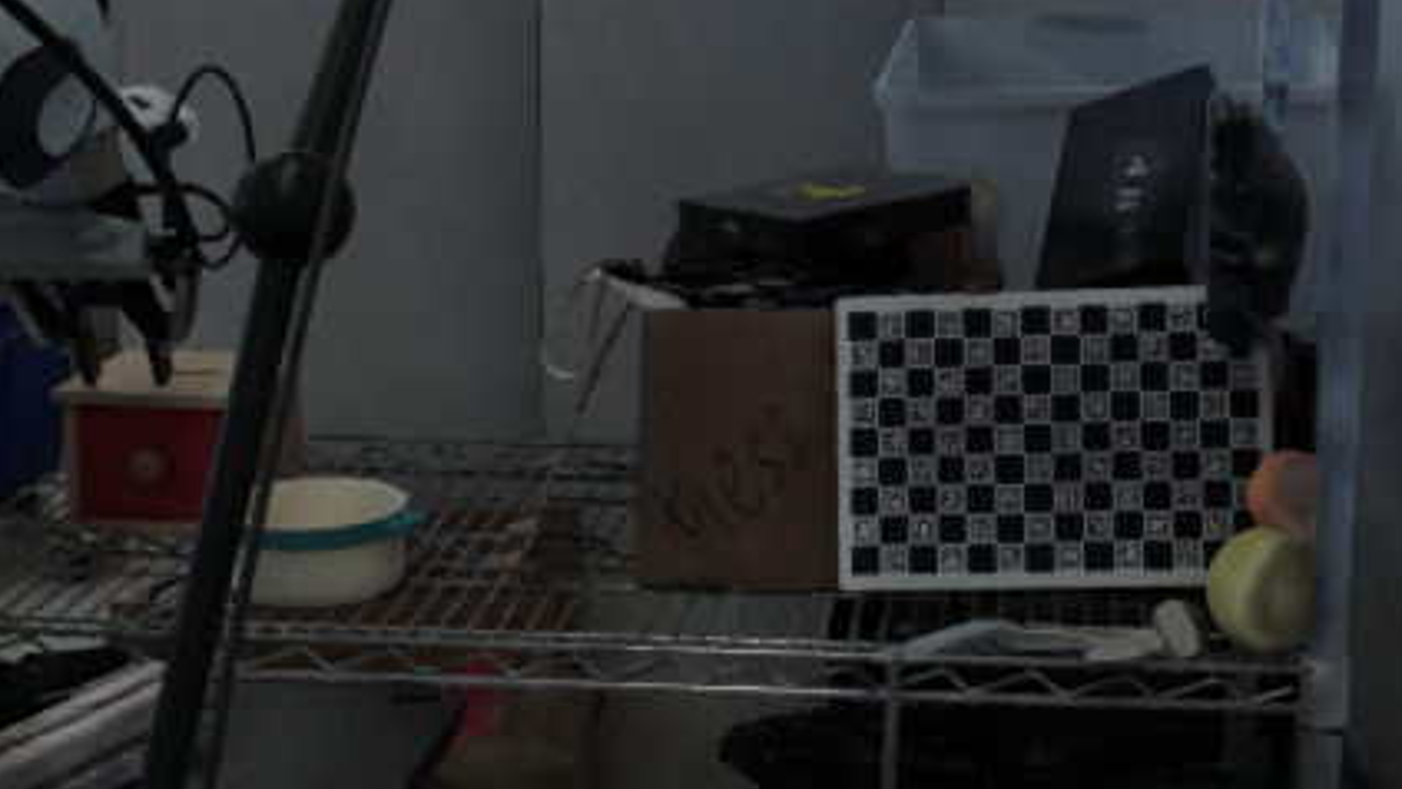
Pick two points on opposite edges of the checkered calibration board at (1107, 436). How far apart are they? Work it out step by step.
Physical size ≈ 30.1 cm
Edges: (838, 441), (1272, 434)
Apparent size = √((1272 − 838)² + (441 − 434)²) = 434 px
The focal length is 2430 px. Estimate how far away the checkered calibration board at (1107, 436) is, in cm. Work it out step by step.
Distance from the camera = focal length × physical size ÷ apparent size = 2430 × 30.1 ÷ 434 = 168.5 cm
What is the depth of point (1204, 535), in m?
1.650
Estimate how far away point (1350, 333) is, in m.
1.562
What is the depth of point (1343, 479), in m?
1.578
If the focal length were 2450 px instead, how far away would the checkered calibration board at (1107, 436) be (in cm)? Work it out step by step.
Distance from the camera = focal length × physical size ÷ apparent size = 2450 × 30.1 ÷ 434 = 169.9 cm
